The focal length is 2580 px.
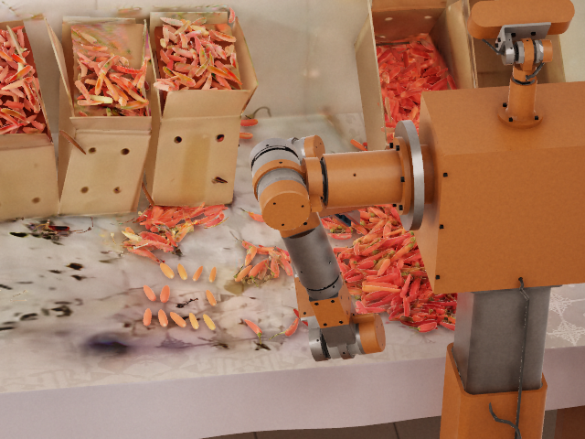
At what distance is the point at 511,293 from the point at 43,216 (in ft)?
3.531

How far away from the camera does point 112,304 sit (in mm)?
4496

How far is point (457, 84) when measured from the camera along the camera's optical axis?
4705 mm

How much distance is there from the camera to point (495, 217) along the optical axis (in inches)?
151.63

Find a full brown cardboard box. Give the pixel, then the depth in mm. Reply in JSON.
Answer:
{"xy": [122, 149], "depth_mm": 4619}

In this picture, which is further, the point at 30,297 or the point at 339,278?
the point at 30,297

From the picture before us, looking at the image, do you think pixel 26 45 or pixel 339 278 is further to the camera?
pixel 26 45

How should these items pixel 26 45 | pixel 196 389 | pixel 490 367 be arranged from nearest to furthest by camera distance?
pixel 490 367 → pixel 196 389 → pixel 26 45

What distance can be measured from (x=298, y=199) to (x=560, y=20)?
46.7 centimetres

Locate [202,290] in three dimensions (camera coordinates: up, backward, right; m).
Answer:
(-0.124, -4.535, -0.158)

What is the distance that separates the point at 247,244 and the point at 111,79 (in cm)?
38.3

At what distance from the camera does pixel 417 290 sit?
4.529m

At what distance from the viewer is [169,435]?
4394 mm

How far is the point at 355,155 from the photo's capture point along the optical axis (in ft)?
12.657

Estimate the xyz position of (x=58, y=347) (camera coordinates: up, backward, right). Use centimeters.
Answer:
(-21.7, -439.5, -39.8)

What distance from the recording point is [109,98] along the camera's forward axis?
4582 mm

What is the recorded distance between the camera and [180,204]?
15.496 ft

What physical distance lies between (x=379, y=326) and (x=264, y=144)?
420 mm
